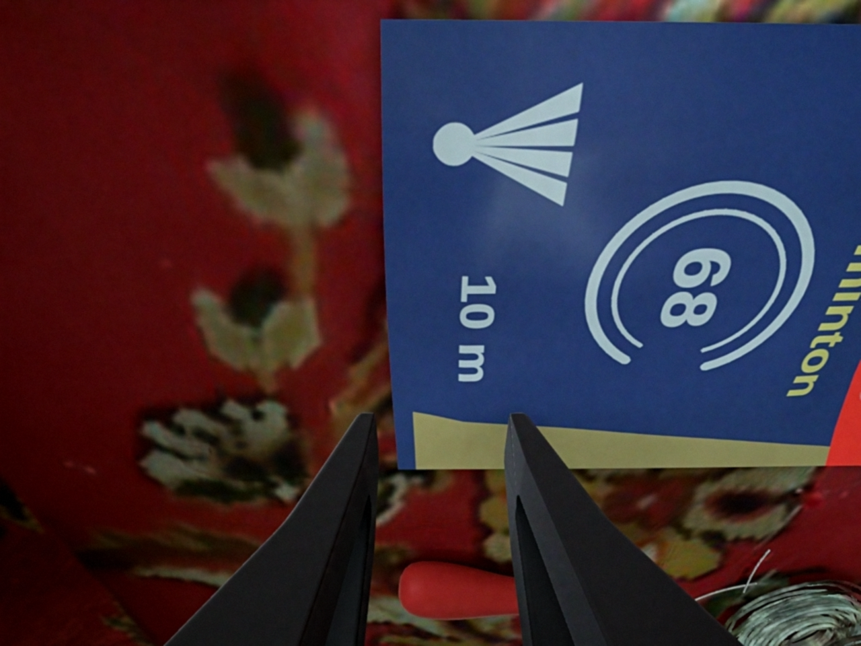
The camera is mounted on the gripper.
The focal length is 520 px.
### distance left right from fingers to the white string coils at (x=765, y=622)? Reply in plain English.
With respect to the gripper tips, the lateral displacement of the white string coils at (x=765, y=622) is 140 millimetres right.

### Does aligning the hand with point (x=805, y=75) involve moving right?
Yes

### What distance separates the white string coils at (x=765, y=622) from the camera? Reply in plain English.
The camera is separated from the white string coils at (x=765, y=622) by 222 millimetres.

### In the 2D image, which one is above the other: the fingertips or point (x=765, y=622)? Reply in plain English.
In the 2D image, the fingertips are above point (x=765, y=622).

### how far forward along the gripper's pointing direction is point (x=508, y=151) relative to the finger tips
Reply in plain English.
The gripper's remaining advance to be level with point (x=508, y=151) is 45 millimetres.

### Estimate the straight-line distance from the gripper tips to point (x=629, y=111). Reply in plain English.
Point (x=629, y=111) sits 79 millimetres from the gripper's fingertips.

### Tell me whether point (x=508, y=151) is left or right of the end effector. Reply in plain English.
The lateral correction needed for point (x=508, y=151) is to the right.

